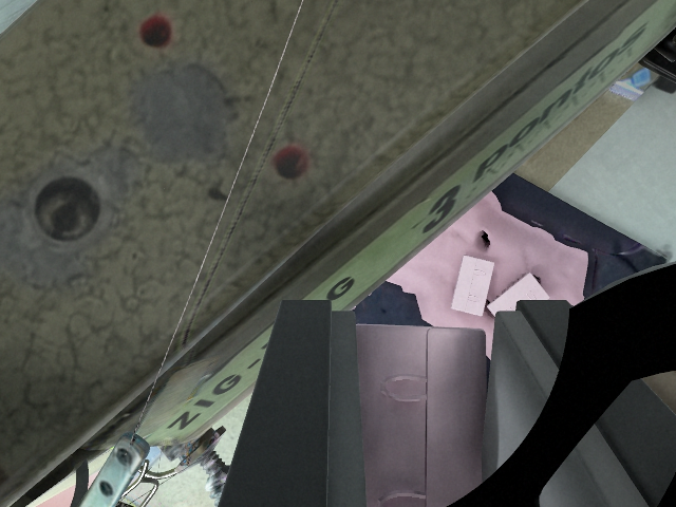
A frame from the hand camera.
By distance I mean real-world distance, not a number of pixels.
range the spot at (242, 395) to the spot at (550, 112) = 12.5 centimeters
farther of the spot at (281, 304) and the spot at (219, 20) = the spot at (219, 20)
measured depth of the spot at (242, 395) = 18.7 centimeters
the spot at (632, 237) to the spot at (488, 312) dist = 10.8 centimeters
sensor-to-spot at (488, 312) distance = 38.0 centimeters
